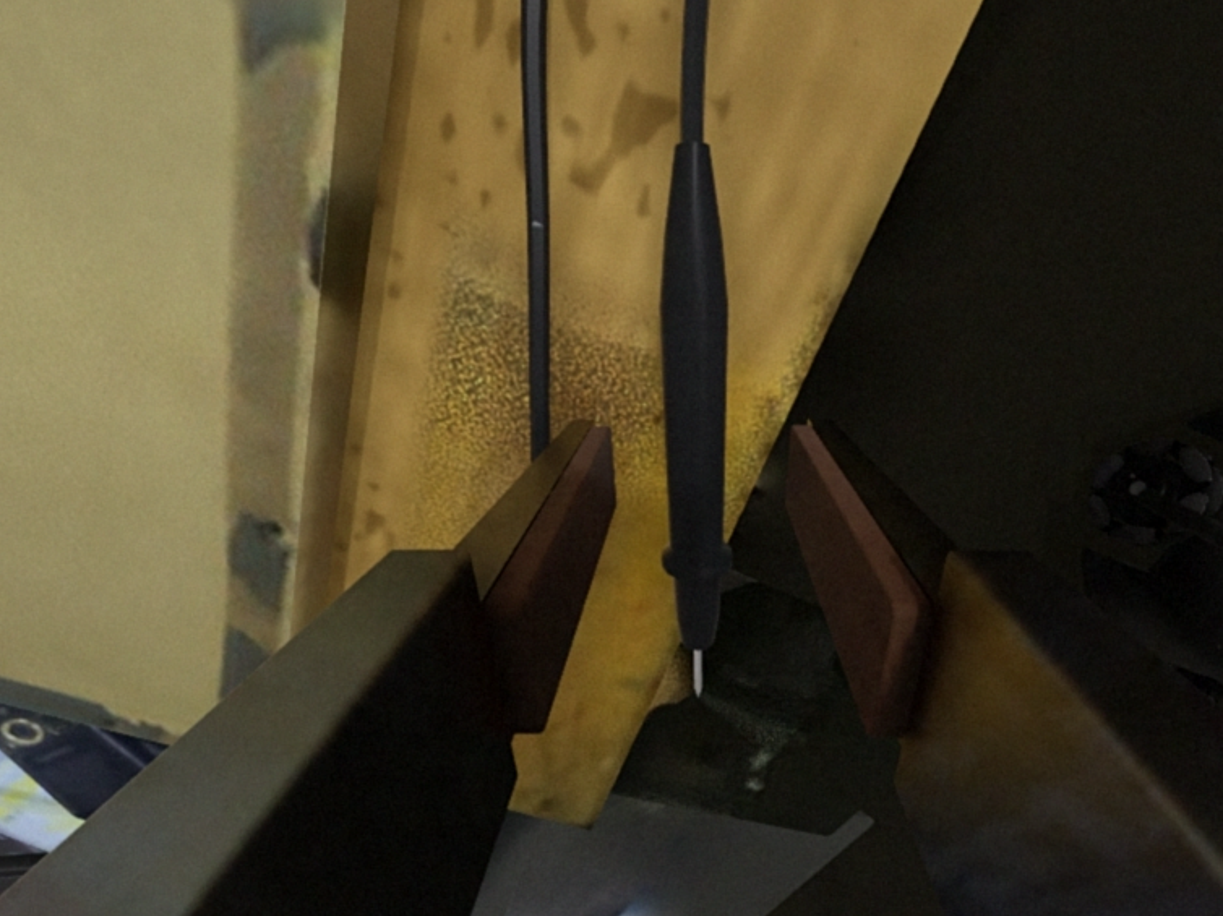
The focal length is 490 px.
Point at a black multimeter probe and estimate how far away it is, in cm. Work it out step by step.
Position in the image: (698, 561)
Opposite edges: (692, 141), (699, 692)
Apparent size = √((699 - 692)² + (692 - 141)²) = 551 px
Real size ≈ 10.4 cm
Distance = focal length × real size / apparent size = 490 × 10.4 / 551 = 9.2 cm
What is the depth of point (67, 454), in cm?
8.2
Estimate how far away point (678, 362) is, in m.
0.08
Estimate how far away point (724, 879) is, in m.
0.41
